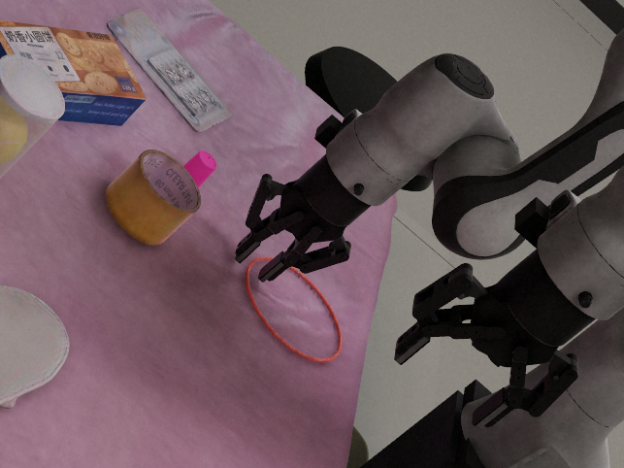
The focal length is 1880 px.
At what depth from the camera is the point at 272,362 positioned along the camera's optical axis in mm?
2047

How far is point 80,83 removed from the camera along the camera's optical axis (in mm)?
2032

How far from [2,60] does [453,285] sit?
0.486 m

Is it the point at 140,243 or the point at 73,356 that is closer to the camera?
the point at 73,356

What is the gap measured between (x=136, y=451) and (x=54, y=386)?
10.0cm

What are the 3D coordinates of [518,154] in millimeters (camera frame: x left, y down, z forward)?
(-222, -85, 2017)

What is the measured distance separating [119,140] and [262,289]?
232 millimetres

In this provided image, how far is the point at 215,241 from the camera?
2123 mm

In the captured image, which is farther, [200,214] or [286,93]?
[286,93]

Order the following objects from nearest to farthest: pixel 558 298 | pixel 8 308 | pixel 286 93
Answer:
pixel 558 298
pixel 8 308
pixel 286 93

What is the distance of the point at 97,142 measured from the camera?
207.7 cm

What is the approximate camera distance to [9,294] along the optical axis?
1.774 metres

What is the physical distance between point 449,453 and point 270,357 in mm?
282

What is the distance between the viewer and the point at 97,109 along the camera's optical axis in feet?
6.805

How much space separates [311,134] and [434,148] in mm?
506

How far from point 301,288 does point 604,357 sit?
357 mm

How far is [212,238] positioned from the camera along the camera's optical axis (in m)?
2.121

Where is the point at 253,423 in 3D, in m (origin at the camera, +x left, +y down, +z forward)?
(0.060, 0.196, 1.949)

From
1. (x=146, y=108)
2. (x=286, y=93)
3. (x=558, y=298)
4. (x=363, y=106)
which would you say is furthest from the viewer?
(x=363, y=106)

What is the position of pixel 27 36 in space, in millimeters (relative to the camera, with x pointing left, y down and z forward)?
(304, -211, 2016)

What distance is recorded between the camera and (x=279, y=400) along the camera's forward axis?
2.011 metres

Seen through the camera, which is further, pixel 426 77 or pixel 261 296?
pixel 261 296

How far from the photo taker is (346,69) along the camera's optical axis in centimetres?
319.9
